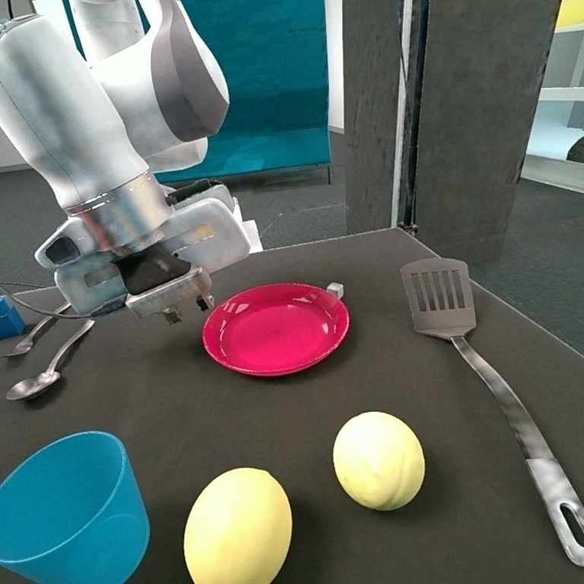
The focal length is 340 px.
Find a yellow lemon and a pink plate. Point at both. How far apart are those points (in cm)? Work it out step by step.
Yellow lemon: pixel (233, 512), depth ~ 19.9 cm
Pink plate: pixel (253, 341), depth ~ 43.6 cm
Offset in the image plane ~ 6.8 cm
Depth offset = 43.6 - 19.9 = 23.7 cm
Straight-line distance = sqrt(offset in the image plane**2 + depth offset**2) = sqrt(6.8**2 + 23.7**2) = 24.7 cm
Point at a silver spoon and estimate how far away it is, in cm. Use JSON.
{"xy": [36, 384], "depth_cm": 40.8}
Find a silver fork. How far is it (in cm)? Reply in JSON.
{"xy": [20, 347], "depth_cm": 47.6}
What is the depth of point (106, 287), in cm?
36.2
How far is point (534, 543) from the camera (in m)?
0.227
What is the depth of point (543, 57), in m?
1.263
